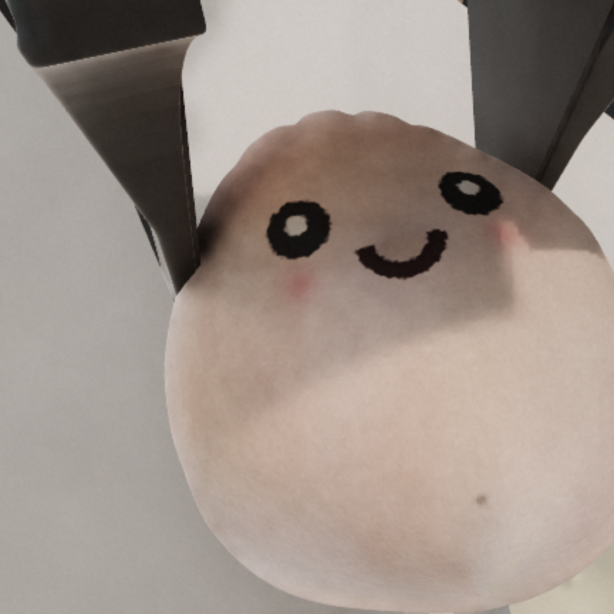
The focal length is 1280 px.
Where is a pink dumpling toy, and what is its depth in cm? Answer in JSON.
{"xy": [395, 353], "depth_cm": 20.5}
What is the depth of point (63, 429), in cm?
31.2
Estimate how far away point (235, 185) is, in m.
0.233
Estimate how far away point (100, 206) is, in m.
0.345
